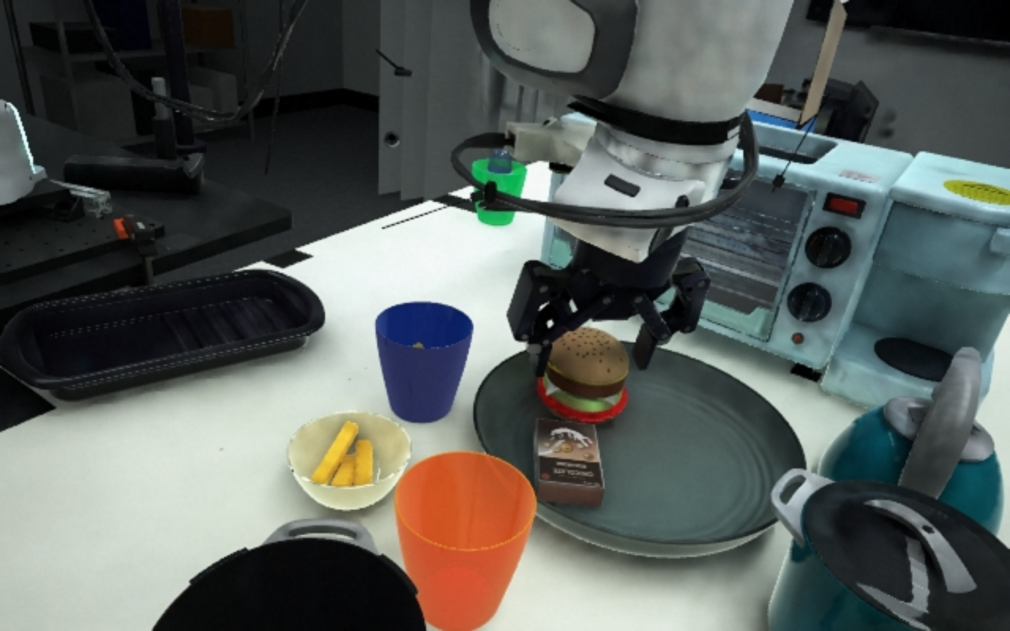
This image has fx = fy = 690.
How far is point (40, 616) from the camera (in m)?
0.38
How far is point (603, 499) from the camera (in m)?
0.49
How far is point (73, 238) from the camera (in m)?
0.74
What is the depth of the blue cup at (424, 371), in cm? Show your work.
Physical size ≈ 10.1 cm
Edges: (424, 301), (424, 422)
Size in pixels = 422 − 301 = 121 px
Depth = focal length × physical size ÷ size in pixels = 690 × 10.1 ÷ 121 = 57.6 cm
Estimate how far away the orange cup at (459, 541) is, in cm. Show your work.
Physical size ≈ 6.7 cm
Edges: (399, 541), (526, 541)
Size in pixels = 526 − 399 = 127 px
Depth = focal length × physical size ÷ size in pixels = 690 × 6.7 ÷ 127 = 36.4 cm
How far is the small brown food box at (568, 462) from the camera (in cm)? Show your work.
Physical size ≈ 5.0 cm
Edges: (533, 462), (601, 462)
Size in pixels = 601 − 533 = 68 px
Depth = focal length × physical size ÷ size in pixels = 690 × 5.0 ÷ 68 = 50.7 cm
